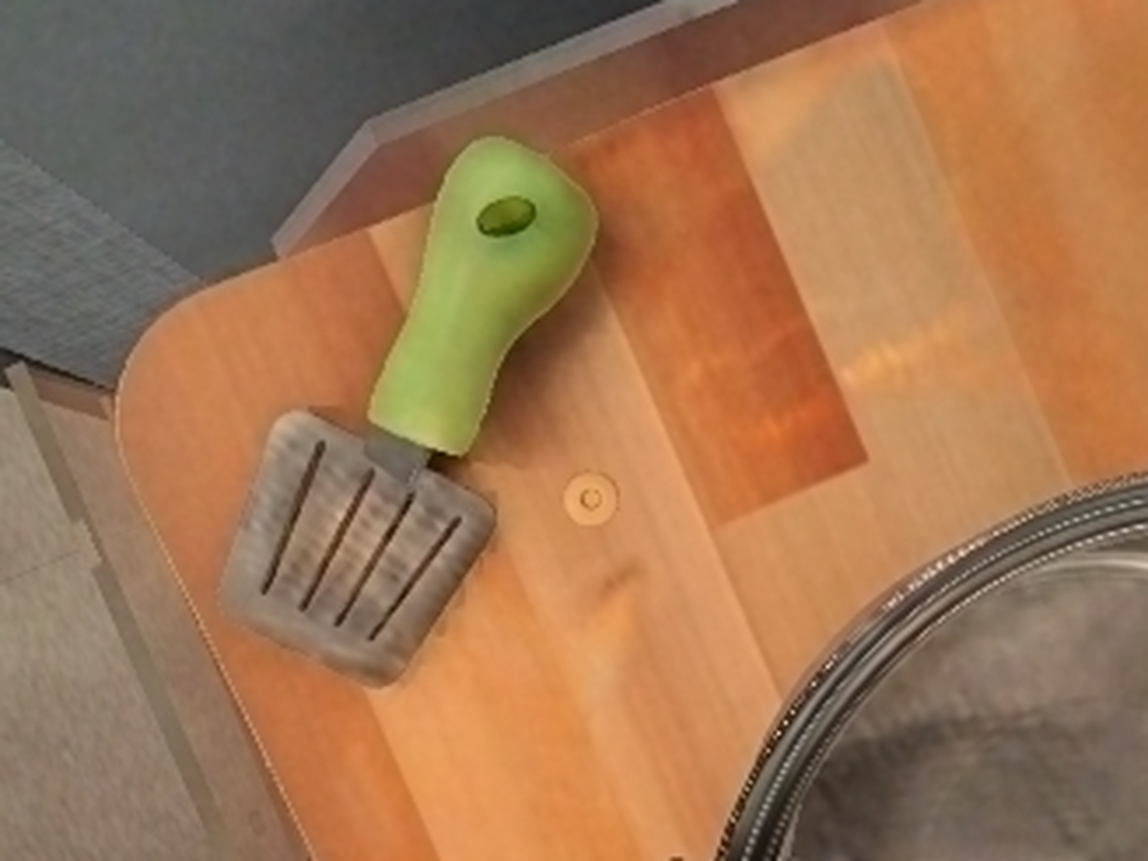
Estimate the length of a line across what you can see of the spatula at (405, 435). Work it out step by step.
Actual size ≈ 8.3 cm
Edge pixels: (297, 652), (544, 158)
Size in pixels = sqrt((544 - 297)^2 + (652 - 158)^2) = 552 px
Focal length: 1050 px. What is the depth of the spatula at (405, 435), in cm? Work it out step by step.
Depth = focal length * actual size / size in pixels = 1050 * 8.3 / 552 = 15.8 cm
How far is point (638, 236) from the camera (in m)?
0.168
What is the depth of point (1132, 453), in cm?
17.4
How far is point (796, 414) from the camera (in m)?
0.170
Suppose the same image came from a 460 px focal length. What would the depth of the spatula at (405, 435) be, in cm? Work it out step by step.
Depth = focal length * actual size / size in pixels = 460 * 8.3 / 552 = 6.9 cm
